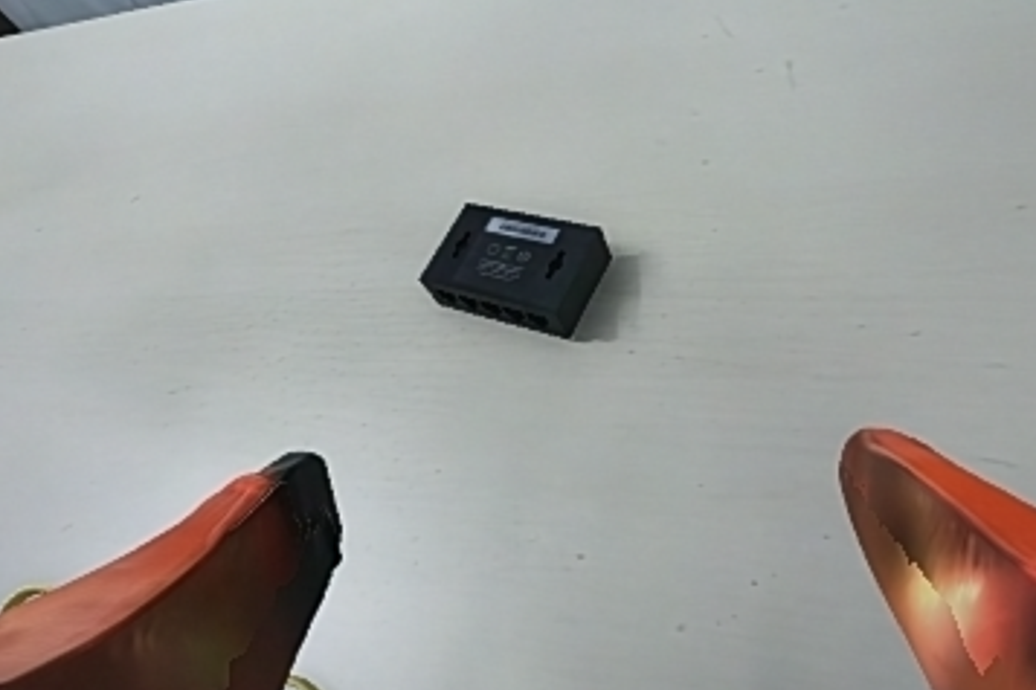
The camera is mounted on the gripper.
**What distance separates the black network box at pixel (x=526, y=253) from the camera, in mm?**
327 mm

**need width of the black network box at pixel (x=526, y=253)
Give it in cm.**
5.7 cm

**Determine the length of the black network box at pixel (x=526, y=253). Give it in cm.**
8.5 cm

